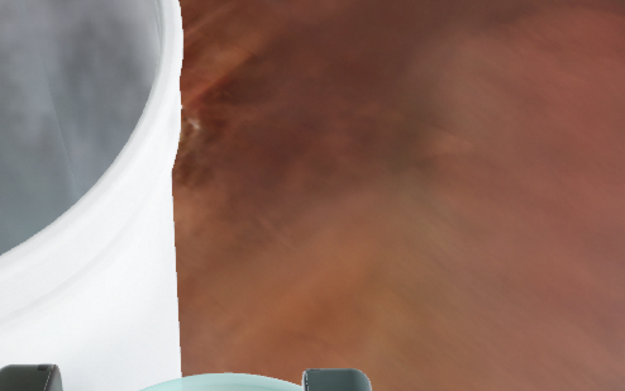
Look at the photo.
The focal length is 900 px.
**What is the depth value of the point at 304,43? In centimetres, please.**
It's roughly 39.2 cm from the lens.

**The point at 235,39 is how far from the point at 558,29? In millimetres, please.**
My estimate is 142 mm.

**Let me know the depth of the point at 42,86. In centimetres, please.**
Roughly 21.1 cm.

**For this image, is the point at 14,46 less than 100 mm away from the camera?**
No

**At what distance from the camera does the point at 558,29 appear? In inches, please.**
15.9 in.

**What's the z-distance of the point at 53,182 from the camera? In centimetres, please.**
Looks like 24.8 cm.

